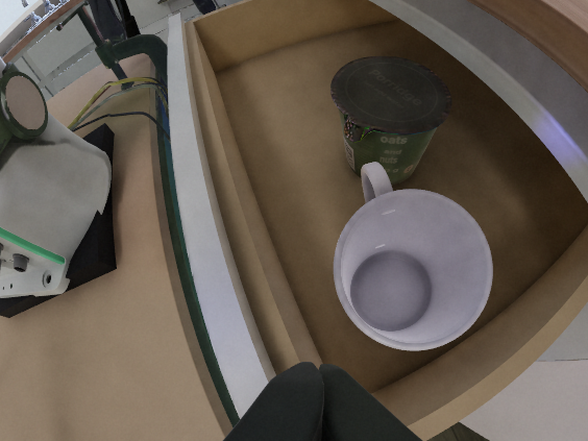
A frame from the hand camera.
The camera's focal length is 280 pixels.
Relative to the gripper, is the green cup seen at (371, 94) on the left? (yes/no)
no

To line the tool tip up with the green cup seen at (371, 94), do you move up or down in the image?
up

Which way is the white mug seen at (418, 249), left or right of the gripper jaws?
right

